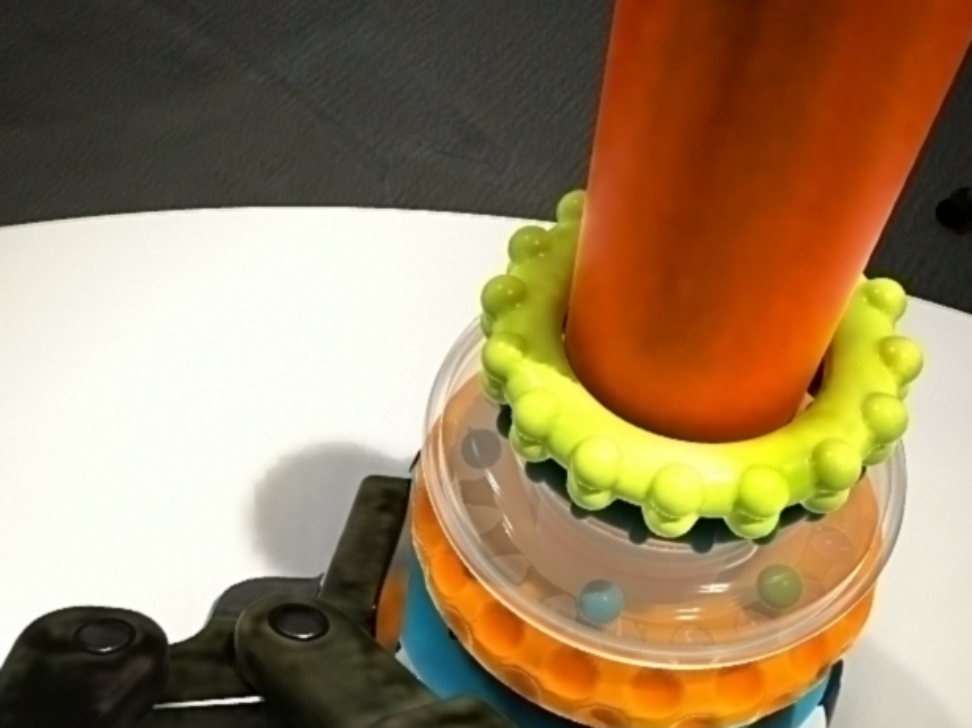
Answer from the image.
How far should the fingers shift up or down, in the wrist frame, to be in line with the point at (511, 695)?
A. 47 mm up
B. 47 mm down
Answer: B. 47 mm down
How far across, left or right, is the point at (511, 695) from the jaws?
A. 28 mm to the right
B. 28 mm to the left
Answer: B. 28 mm to the left
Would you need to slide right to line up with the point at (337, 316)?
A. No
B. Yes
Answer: A. No
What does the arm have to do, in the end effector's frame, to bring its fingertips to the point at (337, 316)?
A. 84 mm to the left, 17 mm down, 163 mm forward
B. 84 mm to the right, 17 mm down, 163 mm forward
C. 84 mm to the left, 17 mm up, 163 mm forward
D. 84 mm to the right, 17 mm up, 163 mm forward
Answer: A. 84 mm to the left, 17 mm down, 163 mm forward
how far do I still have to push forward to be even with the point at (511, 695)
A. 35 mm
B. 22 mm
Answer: B. 22 mm
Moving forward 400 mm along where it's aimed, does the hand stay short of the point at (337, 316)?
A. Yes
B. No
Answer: B. No
